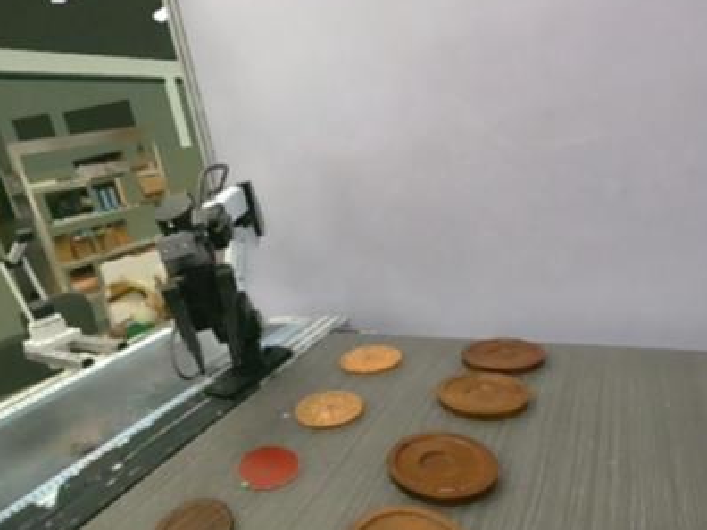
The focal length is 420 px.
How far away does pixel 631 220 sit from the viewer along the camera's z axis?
29.98 inches

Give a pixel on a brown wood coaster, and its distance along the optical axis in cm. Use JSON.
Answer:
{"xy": [504, 389], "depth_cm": 60.9}

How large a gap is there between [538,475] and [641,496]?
75mm

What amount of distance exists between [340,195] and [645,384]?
1.927 ft

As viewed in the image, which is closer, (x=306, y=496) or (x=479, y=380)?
(x=306, y=496)

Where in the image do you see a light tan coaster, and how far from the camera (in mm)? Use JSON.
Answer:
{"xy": [345, 413], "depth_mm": 584}

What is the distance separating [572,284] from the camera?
31.97 inches

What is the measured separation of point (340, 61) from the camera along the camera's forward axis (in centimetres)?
87.0

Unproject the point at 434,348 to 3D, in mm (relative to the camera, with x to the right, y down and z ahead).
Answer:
(123, 157, 779)

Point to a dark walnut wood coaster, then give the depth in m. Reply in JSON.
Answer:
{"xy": [211, 525], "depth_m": 0.386}

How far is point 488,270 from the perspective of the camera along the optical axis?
0.859 metres

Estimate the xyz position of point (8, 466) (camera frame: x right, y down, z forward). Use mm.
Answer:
(-558, 327, 510)

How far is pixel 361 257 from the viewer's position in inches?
37.71

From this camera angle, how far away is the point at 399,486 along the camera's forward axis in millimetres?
438

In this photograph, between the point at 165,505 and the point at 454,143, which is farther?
the point at 454,143

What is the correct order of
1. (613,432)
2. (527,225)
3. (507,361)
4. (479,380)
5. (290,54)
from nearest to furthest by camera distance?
(613,432) → (479,380) → (507,361) → (527,225) → (290,54)

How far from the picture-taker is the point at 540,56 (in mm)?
755

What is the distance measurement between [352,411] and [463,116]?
0.527 m

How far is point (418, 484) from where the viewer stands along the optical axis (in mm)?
435

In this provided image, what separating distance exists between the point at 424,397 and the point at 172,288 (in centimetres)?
38.7
